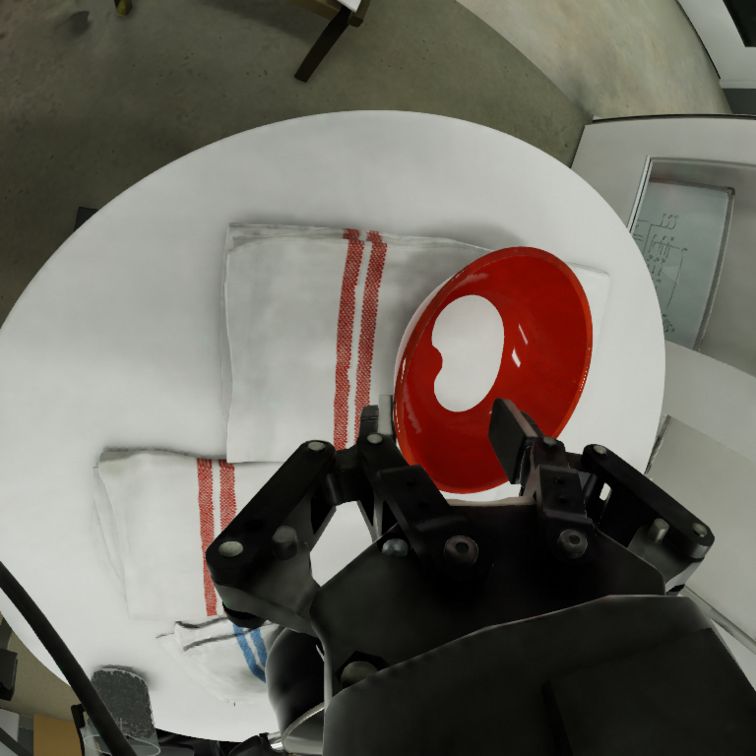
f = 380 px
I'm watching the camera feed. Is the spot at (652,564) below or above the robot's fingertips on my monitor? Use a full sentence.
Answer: The spot at (652,564) appears below the robot's fingertips in the camera image.
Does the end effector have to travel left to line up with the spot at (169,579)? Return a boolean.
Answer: True
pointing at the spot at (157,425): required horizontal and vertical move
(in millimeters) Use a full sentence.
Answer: To center the spot at (157,425) on the tool axis, the gripper moves 162 millimeters to the left and 24 millimeters down.
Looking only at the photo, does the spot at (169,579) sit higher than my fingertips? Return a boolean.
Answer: False.
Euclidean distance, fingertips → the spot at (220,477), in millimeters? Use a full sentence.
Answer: From the fingertips, the distance to the spot at (220,477) comes to 147 millimeters.
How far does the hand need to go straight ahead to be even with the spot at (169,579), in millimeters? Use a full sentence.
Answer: The remaining forward travel before the fingers are even with the spot at (169,579) is 7 millimeters.
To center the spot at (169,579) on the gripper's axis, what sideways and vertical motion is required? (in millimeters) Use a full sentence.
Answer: The alignment correction needed for the spot at (169,579) in gripper coordinates is 185 millimeters to the left and 148 millimeters down.
